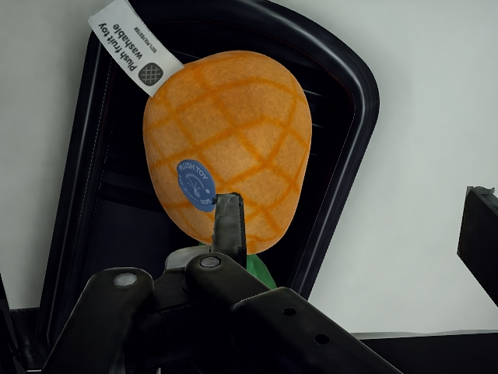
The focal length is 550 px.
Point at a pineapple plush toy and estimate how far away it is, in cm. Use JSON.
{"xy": [226, 133], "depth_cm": 23.0}
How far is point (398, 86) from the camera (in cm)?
31.3
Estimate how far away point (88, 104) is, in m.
0.276
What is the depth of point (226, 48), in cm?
29.7
